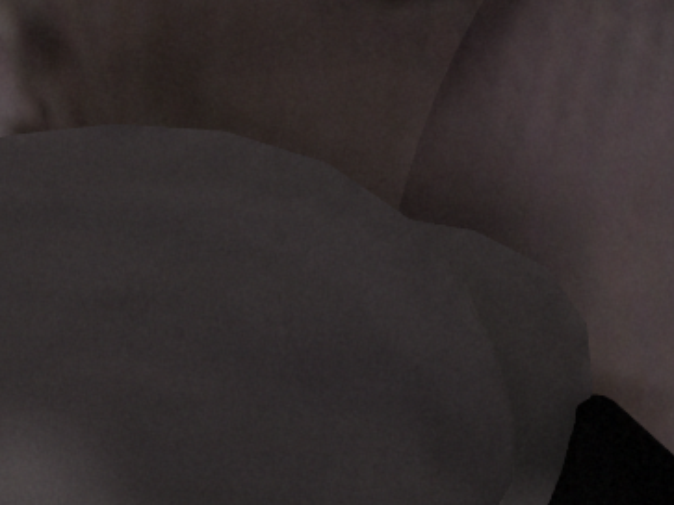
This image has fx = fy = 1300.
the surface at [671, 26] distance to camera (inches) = 5.7
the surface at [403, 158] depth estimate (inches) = 5.8
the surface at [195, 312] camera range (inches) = 3.6
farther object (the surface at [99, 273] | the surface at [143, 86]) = surface at [143, 86]
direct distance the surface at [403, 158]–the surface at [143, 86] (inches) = 1.2
